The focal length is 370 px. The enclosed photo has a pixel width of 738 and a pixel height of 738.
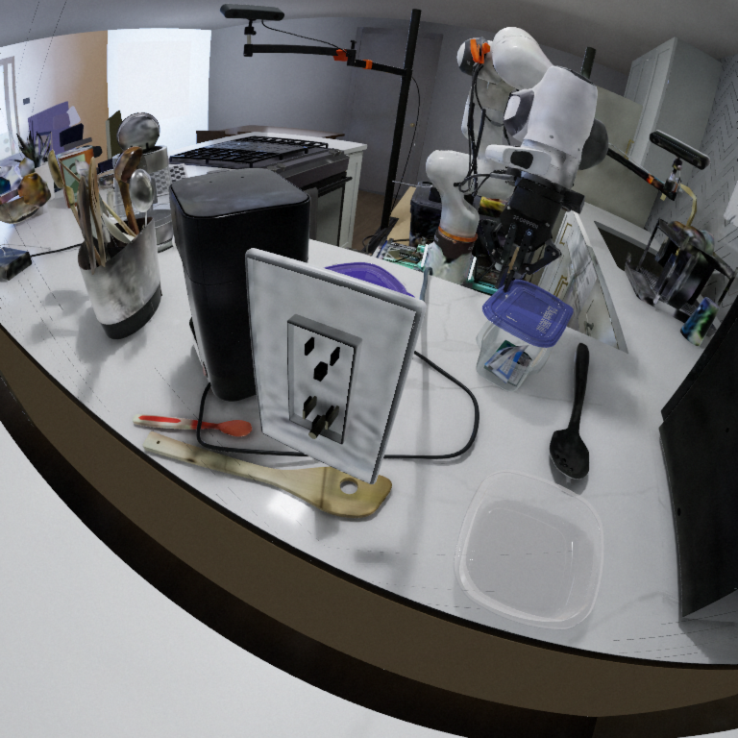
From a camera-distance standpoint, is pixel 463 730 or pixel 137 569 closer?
pixel 463 730

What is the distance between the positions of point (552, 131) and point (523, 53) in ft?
0.99

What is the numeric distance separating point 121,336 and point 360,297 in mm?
558

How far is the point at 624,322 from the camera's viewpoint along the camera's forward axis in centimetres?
80.4

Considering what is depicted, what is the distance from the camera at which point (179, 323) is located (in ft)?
1.88

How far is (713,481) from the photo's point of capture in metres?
0.32

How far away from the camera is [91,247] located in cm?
38.1

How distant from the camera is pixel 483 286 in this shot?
1120mm

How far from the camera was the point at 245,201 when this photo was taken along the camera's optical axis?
333 mm

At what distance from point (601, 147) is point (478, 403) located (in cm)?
45.7

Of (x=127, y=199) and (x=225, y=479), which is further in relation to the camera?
(x=127, y=199)

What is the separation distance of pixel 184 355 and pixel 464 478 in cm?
43.6

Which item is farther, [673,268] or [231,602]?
[231,602]

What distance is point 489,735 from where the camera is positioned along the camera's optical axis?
2.363ft

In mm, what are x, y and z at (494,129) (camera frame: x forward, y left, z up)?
(780, -322, 616)

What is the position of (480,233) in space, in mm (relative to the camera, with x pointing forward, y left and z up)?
(1147, -374, 454)

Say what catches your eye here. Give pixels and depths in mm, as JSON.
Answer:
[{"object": "wooden ladle", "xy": [131, 154], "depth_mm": 487}, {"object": "blue lid", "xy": [528, 314], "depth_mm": 509}, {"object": "clear plastic container", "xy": [500, 509], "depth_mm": 396}, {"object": "socket", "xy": [327, 326], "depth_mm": 153}, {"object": "wooden utensil", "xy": [322, 480], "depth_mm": 392}]

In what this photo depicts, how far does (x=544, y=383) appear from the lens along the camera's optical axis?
1.891 feet
